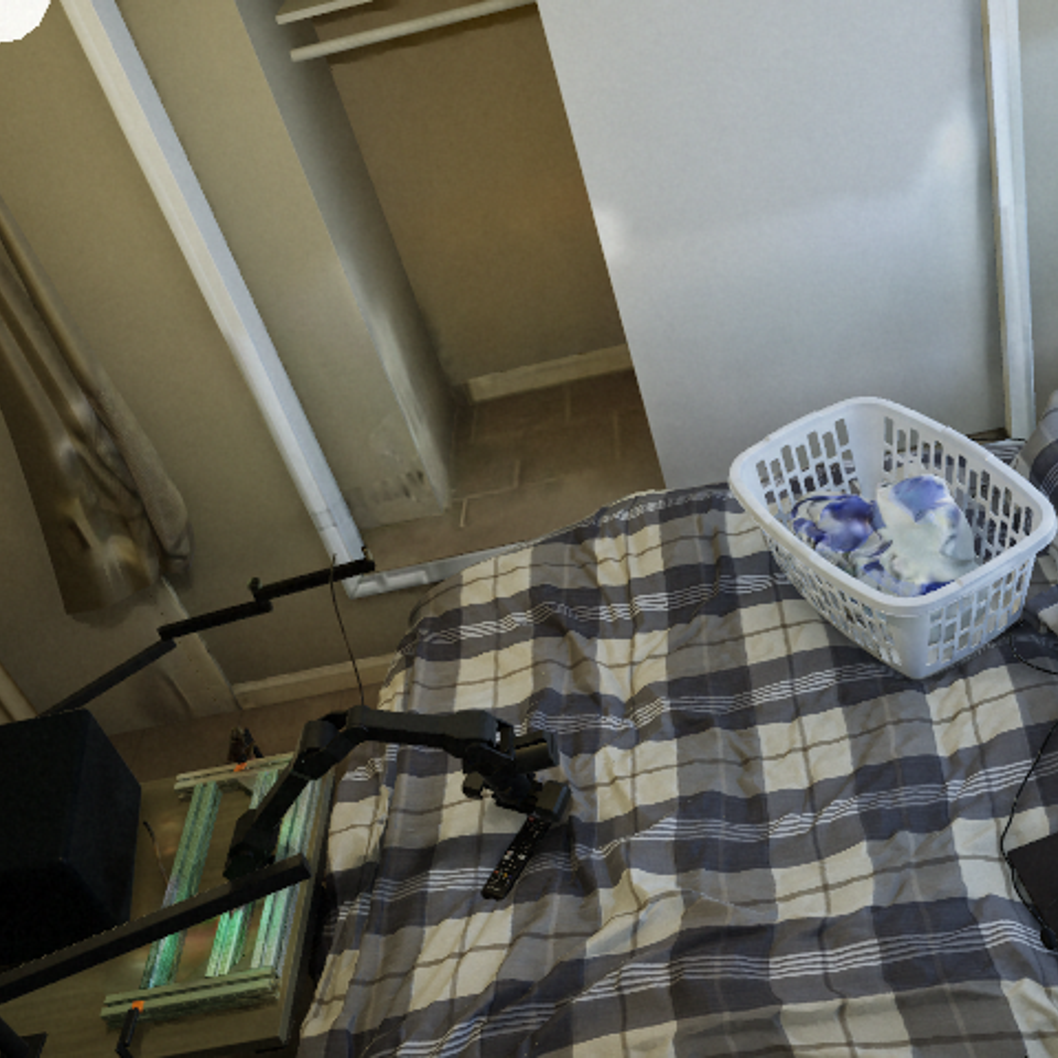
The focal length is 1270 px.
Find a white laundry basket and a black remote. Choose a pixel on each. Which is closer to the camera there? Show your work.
White laundry basket: at (865, 419), depth ≈ 258.5 cm
Black remote: at (530, 832), depth ≈ 217.1 cm
Depths: 217.1 < 258.5
Closer: black remote
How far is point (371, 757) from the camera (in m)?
2.416
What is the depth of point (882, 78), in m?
2.734
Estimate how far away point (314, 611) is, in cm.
349.2
